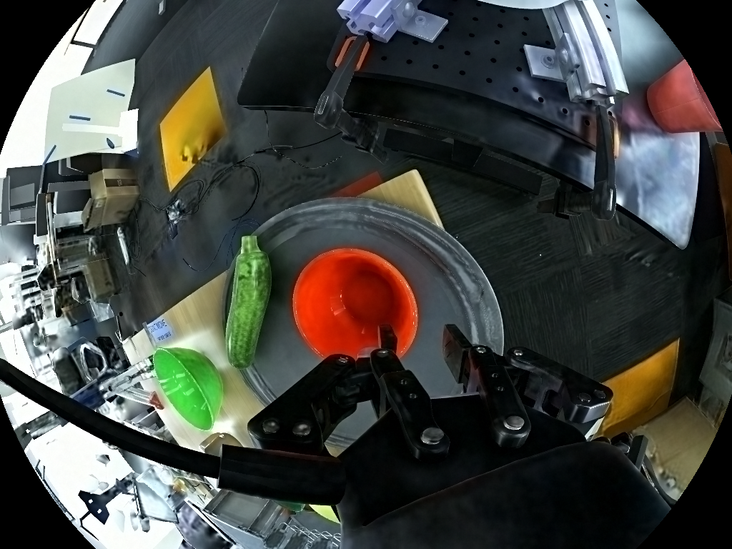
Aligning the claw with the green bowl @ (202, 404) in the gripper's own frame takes 33.4 cm to the left and 24.0 cm down.
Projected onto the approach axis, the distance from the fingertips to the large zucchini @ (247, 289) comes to 10.2 cm.
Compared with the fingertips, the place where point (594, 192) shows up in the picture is higher.
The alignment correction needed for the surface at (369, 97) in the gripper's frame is 2.9 cm to the left and 19.8 cm up.
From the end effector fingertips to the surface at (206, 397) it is 33.0 cm.
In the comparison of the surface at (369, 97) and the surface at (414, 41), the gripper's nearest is the surface at (369, 97).
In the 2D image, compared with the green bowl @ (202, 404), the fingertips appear higher.
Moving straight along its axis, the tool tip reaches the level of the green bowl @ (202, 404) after 17.1 cm.
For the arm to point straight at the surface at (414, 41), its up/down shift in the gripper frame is 25.6 cm up.
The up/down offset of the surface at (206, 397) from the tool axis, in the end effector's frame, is 16.4 cm down.
